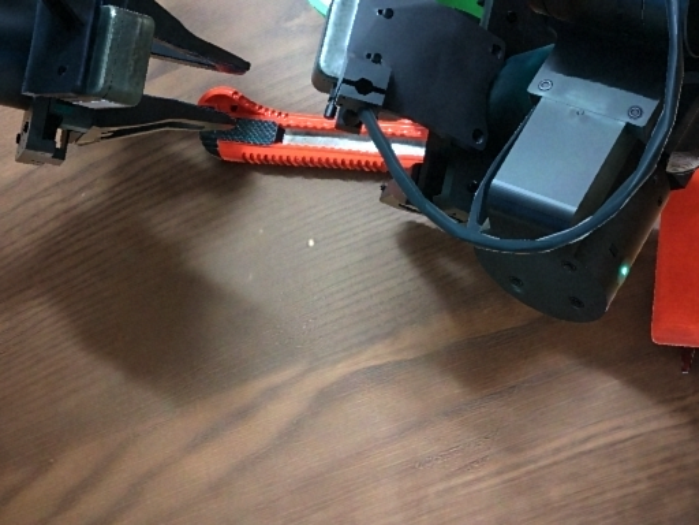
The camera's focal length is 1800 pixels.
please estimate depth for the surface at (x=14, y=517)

The camera is 91.3 centimetres from the surface at (x=14, y=517).

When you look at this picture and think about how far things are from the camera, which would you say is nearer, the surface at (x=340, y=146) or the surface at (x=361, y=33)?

The surface at (x=361, y=33) is closest.

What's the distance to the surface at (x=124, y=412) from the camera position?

Close to 90.6 centimetres.

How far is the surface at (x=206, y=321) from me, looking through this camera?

Somewhere near 90.3 centimetres.

